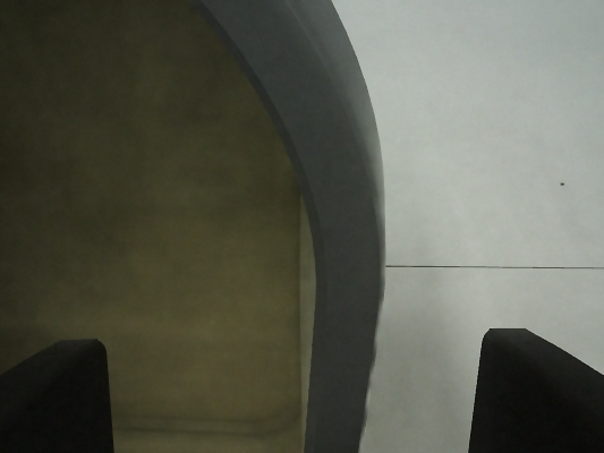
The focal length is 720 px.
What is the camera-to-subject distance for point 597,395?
6.9 cm

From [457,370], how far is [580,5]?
1.908 ft

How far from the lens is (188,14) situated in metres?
0.27

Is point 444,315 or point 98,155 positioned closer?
point 98,155

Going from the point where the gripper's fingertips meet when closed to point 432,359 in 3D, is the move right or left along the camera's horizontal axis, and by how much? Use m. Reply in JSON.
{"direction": "right", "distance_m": 0.083}

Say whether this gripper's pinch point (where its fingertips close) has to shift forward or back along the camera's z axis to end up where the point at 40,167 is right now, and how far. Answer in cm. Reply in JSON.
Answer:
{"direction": "forward", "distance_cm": 21.5}

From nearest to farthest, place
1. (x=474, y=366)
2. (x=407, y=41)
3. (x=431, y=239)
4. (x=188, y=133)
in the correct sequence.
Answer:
(x=188, y=133) → (x=474, y=366) → (x=431, y=239) → (x=407, y=41)

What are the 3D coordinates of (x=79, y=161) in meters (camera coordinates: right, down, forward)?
(-0.096, -0.028, 0.310)

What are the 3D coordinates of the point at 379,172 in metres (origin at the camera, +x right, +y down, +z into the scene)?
(0.008, -0.005, 0.071)

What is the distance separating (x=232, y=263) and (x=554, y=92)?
47.4 centimetres

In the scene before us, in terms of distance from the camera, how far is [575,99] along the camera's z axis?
684 millimetres

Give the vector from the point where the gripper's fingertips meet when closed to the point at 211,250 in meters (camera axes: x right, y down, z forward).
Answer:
(-0.041, -0.011, 0.238)

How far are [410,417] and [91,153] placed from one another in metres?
0.24

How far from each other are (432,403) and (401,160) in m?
0.24

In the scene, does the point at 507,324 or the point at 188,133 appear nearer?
the point at 188,133

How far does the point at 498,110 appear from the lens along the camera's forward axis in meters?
0.67

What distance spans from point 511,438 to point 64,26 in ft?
0.81

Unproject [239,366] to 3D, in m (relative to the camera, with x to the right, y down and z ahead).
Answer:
(-0.033, 0.074, 0.379)

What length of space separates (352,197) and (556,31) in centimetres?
80.6

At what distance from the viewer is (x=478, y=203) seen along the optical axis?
56.5 cm

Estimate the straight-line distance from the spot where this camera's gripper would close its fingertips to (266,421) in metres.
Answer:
0.32

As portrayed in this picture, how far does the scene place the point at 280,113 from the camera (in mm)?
62

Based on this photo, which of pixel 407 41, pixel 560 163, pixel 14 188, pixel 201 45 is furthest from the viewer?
pixel 407 41

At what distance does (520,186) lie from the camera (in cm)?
58.2

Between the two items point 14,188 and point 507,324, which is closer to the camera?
point 14,188

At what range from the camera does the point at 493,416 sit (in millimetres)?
87

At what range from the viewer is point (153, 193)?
31.7 cm
